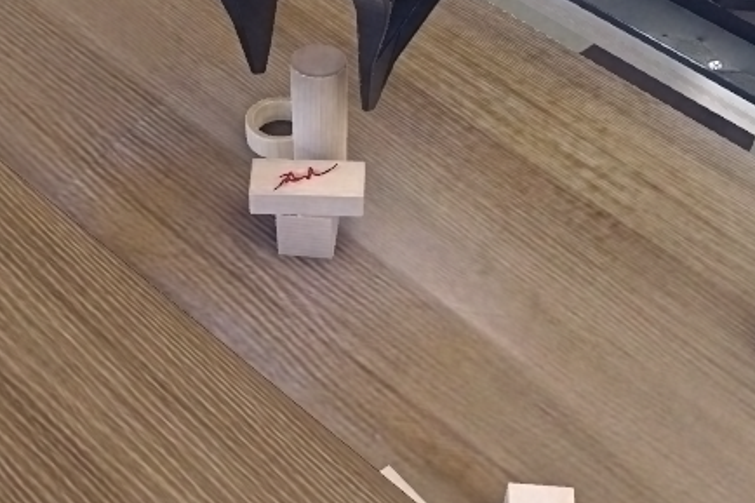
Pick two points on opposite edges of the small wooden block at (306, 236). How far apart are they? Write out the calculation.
True span ≈ 3.2 cm
Edges: (276, 235), (335, 237)
Span in pixels = sqrt((335 - 276)^2 + (237 - 235)^2) = 59 px
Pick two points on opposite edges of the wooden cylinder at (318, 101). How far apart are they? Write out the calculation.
True span ≈ 2.9 cm
Edges: (292, 101), (346, 101)
Span in pixels = 346 - 292 = 54 px
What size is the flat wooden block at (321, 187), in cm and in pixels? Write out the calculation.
True span ≈ 6.0 cm
Edges: (250, 185), (363, 189)
Span in pixels = sqrt((363 - 250)^2 + (189 - 185)^2) = 113 px
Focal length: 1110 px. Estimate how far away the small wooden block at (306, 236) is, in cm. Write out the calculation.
Distance = focal length * true span / span in pixels = 1110 * 3.2 / 59 = 60.2 cm
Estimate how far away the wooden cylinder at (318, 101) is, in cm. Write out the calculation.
Distance = focal length * true span / span in pixels = 1110 * 2.9 / 54 = 59.6 cm
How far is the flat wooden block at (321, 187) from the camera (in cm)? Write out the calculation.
Distance = focal length * true span / span in pixels = 1110 * 6.0 / 113 = 58.9 cm
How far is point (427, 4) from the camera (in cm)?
56.4
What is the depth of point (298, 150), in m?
0.617
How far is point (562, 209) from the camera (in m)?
0.649
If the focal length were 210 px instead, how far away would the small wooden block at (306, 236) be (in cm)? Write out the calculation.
Distance = focal length * true span / span in pixels = 210 * 3.2 / 59 = 11.4 cm
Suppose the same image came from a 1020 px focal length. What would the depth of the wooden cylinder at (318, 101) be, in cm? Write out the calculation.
Distance = focal length * true span / span in pixels = 1020 * 2.9 / 54 = 54.8 cm
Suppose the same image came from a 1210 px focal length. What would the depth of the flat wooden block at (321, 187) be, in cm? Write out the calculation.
Distance = focal length * true span / span in pixels = 1210 * 6.0 / 113 = 64.2 cm
